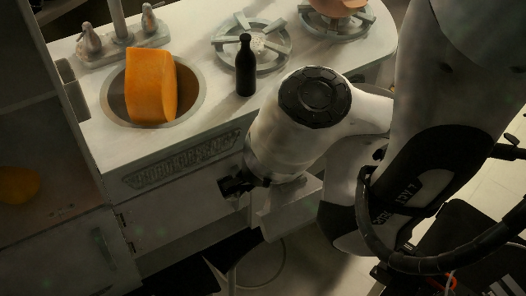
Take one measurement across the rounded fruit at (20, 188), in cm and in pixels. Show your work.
Actual span ~ 5.3 cm
Edge pixels: (20, 167), (20, 203)
Span in the image = 203 - 167 = 36 px
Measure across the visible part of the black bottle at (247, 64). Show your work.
Actual span ~ 3.1 cm
Edge pixels: (235, 64), (256, 64)
Span in the image = 256 - 235 = 21 px
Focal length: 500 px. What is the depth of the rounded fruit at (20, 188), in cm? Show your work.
Distance = focal length * actual span / span in the image = 500 * 5.3 / 36 = 73.6 cm
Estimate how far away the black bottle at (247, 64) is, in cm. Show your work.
Distance = focal length * actual span / span in the image = 500 * 3.1 / 21 = 73.8 cm
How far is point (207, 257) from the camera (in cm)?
112.8
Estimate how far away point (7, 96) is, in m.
0.560
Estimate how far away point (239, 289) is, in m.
1.505
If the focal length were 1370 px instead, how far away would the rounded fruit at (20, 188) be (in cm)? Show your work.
Distance = focal length * actual span / span in the image = 1370 * 5.3 / 36 = 201.7 cm
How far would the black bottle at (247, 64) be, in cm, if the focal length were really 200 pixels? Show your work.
Distance = focal length * actual span / span in the image = 200 * 3.1 / 21 = 29.5 cm
